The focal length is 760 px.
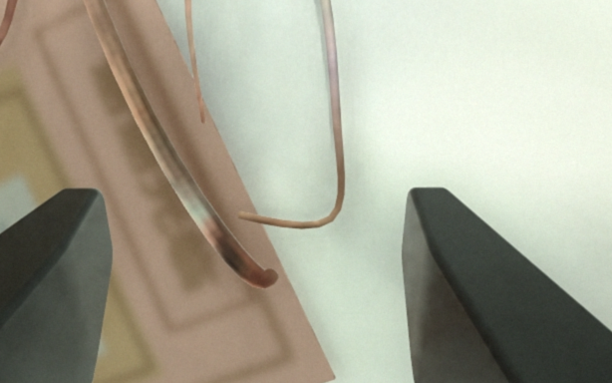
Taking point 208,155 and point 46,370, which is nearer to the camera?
point 46,370

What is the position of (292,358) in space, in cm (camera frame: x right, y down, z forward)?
(-0.2, 3.0, 13.7)

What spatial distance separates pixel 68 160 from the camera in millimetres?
142

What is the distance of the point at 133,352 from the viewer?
144 mm

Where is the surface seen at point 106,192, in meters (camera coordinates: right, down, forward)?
(-0.037, 0.000, 0.141)

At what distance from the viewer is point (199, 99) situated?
0.405ft

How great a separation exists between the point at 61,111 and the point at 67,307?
0.253ft

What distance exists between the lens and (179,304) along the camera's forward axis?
0.461 feet

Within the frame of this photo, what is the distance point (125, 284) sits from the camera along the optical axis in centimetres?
14.3

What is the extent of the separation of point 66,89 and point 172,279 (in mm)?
40

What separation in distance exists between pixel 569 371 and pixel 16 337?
1.70 inches

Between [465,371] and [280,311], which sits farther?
[280,311]

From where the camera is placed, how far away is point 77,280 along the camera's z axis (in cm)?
7.5

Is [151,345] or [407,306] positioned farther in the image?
[151,345]

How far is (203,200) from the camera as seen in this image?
0.130m

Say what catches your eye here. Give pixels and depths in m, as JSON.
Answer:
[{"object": "wire glasses", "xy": [211, 219], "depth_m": 0.129}]

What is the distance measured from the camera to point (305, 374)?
137 mm
